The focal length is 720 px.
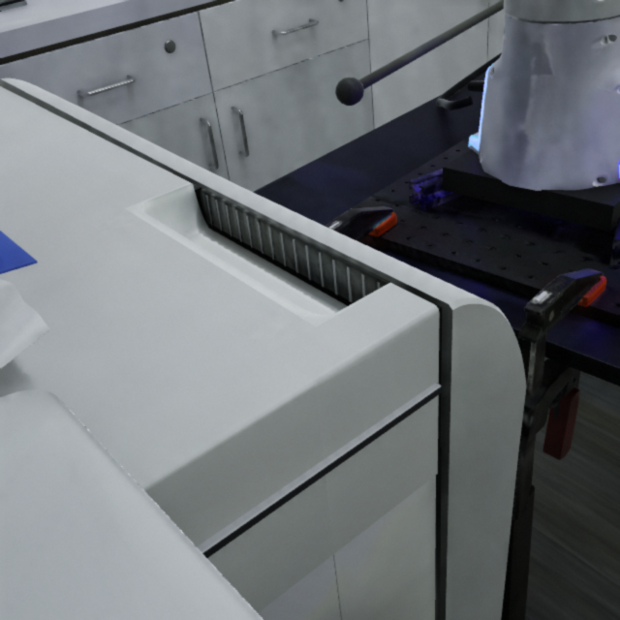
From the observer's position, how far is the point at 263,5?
1.485m

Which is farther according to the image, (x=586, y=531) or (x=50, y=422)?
(x=586, y=531)

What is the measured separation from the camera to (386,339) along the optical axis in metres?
0.178

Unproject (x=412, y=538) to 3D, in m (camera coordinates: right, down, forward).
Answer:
(0.032, 0.072, 0.228)

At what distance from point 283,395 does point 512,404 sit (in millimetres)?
101

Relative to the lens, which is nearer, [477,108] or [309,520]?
[309,520]

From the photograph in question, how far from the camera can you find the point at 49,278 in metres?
0.219

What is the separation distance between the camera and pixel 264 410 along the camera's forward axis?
0.525 ft

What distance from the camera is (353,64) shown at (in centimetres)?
169.8

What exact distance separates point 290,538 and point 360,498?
0.97 inches

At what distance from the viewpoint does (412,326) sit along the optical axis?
0.183 meters

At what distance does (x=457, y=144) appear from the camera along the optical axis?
2.832 feet

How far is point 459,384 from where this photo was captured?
0.677 feet

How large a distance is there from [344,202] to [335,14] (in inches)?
38.67

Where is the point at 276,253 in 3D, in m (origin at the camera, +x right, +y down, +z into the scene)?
(-0.011, -0.019, 0.245)

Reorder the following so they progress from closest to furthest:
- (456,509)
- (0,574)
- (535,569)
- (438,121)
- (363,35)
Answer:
(0,574)
(456,509)
(438,121)
(535,569)
(363,35)

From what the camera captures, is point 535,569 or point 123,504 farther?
point 535,569

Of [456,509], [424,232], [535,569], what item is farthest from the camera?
[535,569]

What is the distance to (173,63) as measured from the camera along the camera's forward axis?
55.38 inches

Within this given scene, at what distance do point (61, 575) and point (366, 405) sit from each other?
0.405 feet

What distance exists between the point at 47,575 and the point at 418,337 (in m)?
0.132

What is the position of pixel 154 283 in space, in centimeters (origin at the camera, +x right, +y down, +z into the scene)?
(-4.5, -0.8, 21.0)

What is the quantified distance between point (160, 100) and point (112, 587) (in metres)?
1.450
